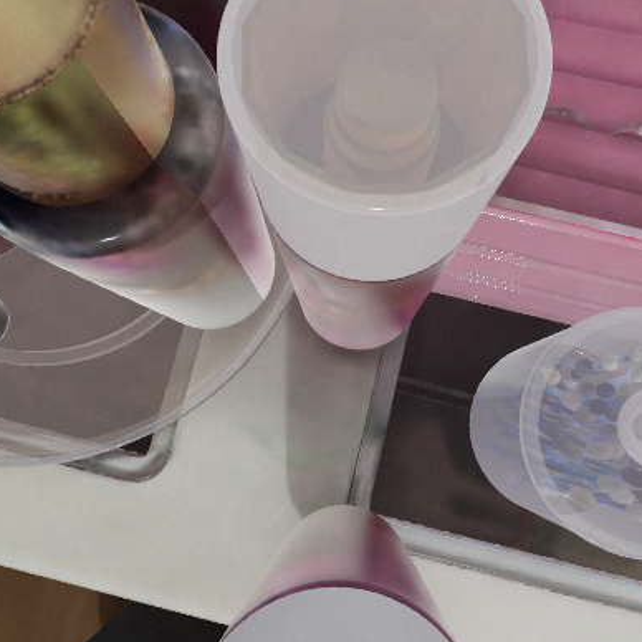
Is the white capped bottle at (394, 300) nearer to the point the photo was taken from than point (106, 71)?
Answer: Nope
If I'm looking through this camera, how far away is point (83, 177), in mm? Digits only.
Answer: 112
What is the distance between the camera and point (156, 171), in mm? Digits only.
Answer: 126
